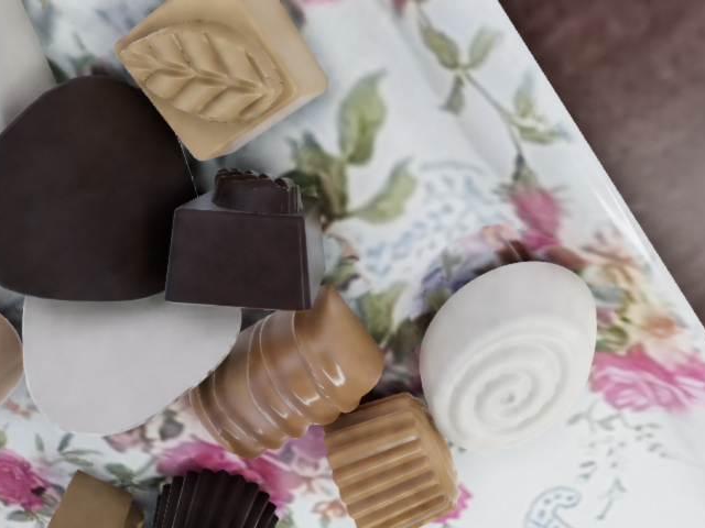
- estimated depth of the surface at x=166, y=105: 0.08 metres.
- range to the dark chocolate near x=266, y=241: 0.08 metres.
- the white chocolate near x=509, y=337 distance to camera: 0.08 metres.
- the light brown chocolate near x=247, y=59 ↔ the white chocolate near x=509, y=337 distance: 0.06 metres.
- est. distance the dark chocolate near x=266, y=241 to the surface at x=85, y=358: 0.04 metres.
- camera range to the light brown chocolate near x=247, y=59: 0.07 metres.
